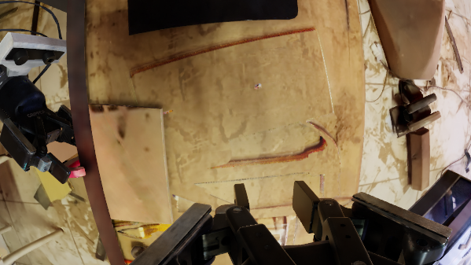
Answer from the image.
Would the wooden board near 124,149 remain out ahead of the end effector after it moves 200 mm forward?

no

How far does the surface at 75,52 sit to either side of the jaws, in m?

It's 0.203 m left.

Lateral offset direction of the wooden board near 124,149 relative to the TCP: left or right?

I'm going with left.

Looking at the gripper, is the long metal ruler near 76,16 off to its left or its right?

Looks like left.

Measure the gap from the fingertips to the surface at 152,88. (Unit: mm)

I estimate 175 mm.

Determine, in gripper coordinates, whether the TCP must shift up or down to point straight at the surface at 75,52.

The gripper should go up.

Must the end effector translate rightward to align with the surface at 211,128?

no

